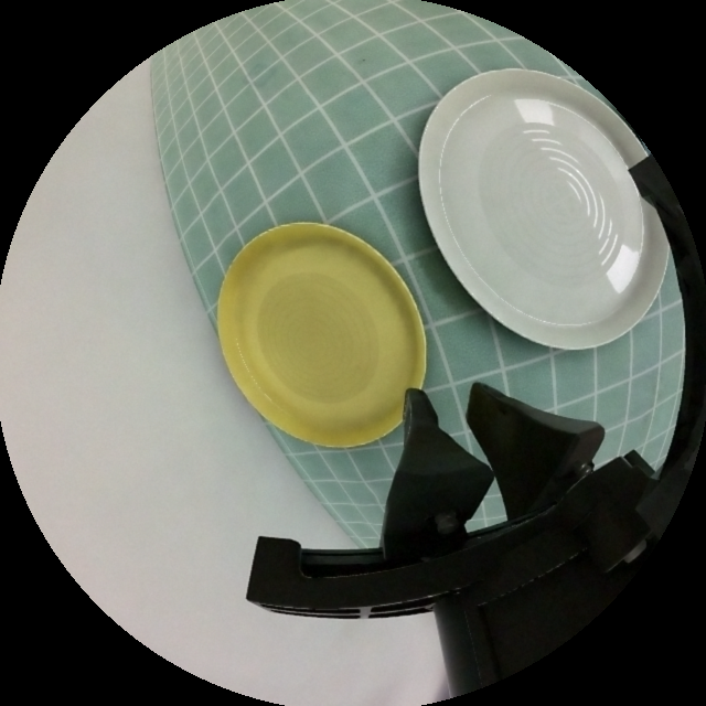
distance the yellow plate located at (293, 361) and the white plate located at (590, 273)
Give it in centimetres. 23.9cm
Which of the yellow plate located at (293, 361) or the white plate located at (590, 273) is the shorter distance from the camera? the white plate
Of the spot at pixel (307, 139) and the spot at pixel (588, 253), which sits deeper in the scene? the spot at pixel (307, 139)
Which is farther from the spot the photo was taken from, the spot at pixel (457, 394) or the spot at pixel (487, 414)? the spot at pixel (457, 394)
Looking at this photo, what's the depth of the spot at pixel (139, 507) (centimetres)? 11.8cm
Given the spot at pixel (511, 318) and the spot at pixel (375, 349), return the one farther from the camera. the spot at pixel (375, 349)
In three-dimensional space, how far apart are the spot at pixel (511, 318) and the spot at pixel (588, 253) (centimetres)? 7.5cm
